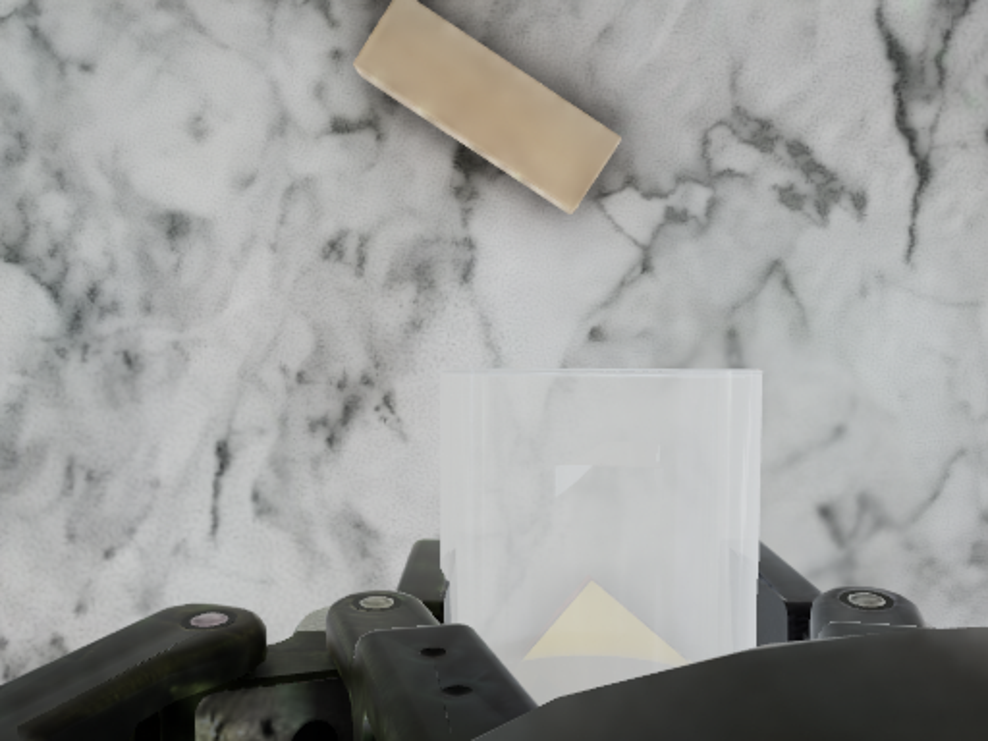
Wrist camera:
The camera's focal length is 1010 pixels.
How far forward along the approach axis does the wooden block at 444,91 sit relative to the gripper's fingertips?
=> 12.8 centimeters
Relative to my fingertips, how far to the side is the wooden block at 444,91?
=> 2.9 centimeters to the left
